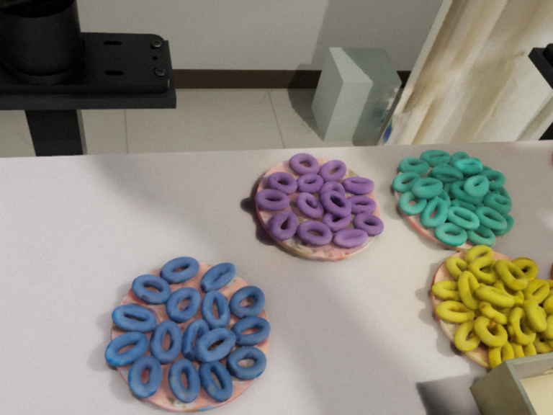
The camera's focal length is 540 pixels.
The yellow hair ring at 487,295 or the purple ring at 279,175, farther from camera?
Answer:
the purple ring
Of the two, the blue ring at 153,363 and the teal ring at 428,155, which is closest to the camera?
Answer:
the blue ring
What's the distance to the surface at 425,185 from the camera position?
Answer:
44.5 cm
